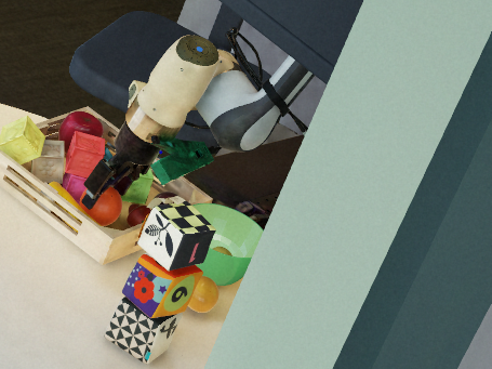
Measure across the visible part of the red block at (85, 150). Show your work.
Real size ≈ 7.4 cm
Edge pixels: (79, 176), (90, 135)
Apparent size = √((90 - 79)² + (176 - 135)²) = 42 px
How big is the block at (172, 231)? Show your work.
Real size ≈ 11.5 cm
Edge pixels: (150, 212), (204, 259)
Apparent size = √((204 - 150)² + (259 - 212)²) = 72 px
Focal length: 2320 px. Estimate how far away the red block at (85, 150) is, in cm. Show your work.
Depth = focal length · real size / apparent size = 2320 · 7.4 / 42 = 408.8 cm
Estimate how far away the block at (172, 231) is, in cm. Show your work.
Depth = focal length · real size / apparent size = 2320 · 11.5 / 72 = 370.6 cm
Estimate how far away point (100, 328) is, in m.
3.677
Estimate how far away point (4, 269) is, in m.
3.723
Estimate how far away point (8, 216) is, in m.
3.853
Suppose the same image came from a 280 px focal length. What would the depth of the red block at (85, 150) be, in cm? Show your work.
Depth = focal length · real size / apparent size = 280 · 7.4 / 42 = 49.3 cm
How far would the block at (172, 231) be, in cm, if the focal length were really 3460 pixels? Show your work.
Depth = focal length · real size / apparent size = 3460 · 11.5 / 72 = 552.6 cm
